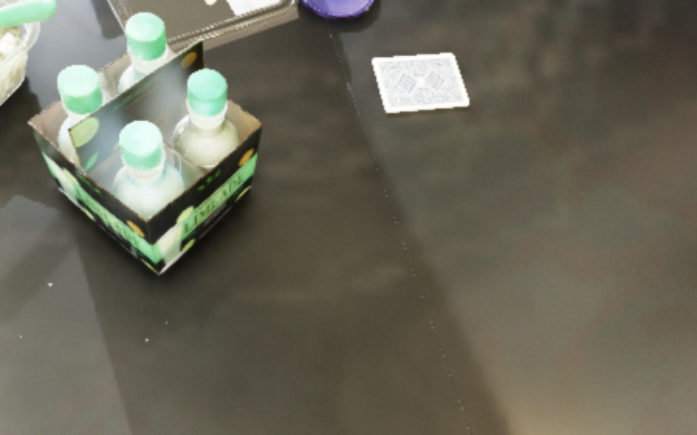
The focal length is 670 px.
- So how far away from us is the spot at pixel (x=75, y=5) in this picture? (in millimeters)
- 629 mm
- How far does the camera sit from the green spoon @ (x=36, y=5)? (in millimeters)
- 531 mm
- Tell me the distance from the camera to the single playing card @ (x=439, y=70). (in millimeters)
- 678 mm
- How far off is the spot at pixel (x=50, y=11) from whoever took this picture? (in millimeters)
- 530 mm
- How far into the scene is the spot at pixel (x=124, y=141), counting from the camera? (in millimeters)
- 400 mm
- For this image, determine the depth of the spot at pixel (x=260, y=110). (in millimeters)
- 622 mm
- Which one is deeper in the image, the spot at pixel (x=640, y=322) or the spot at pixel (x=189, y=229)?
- The spot at pixel (x=640, y=322)
